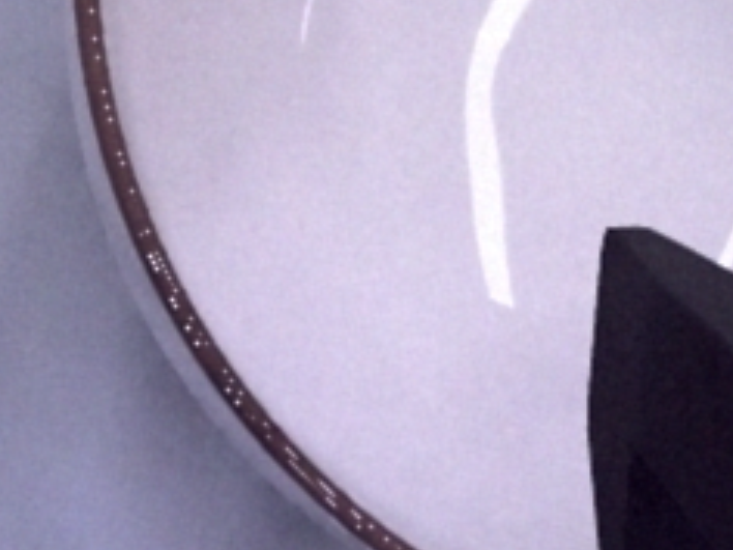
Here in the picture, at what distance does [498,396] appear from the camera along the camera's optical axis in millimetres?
223

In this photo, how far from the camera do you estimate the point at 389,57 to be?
9.04 inches

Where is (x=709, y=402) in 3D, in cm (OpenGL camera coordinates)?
(1.5, -0.6, -9.8)

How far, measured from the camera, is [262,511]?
0.750 feet

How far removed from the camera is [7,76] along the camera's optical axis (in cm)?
22.8

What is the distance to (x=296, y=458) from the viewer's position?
6.45 inches

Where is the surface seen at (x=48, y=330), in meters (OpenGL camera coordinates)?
(-0.033, -0.006, -0.226)

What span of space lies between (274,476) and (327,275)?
1.94 inches

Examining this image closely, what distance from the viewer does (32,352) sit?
0.738ft

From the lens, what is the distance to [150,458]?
0.227 meters

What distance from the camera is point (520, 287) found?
230 mm

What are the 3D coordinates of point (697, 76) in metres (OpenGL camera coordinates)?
(0.035, 0.021, -0.238)

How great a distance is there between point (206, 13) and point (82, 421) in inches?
1.72

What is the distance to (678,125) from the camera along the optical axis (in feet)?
0.778
